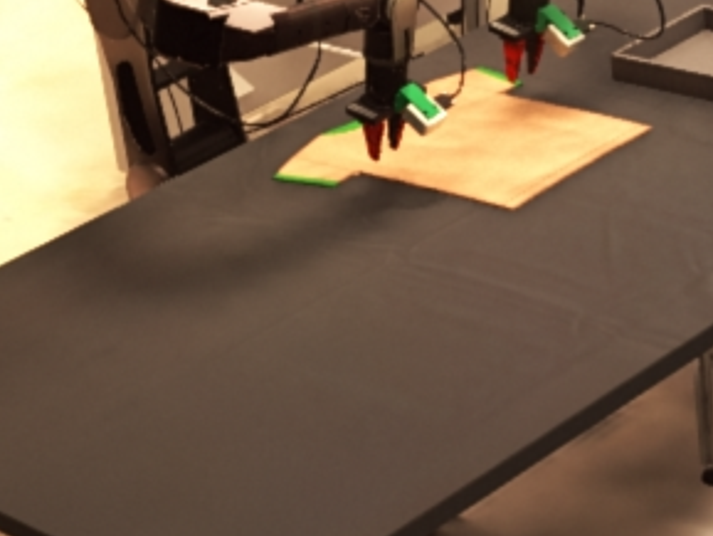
The range from the camera to pixel x=704, y=139 is 3.43 m.
As far as I can tell, pixel x=191, y=354 is 3.05 m from the camera.
Pixel x=188, y=292 appears at a camera distance of 3.21 m.
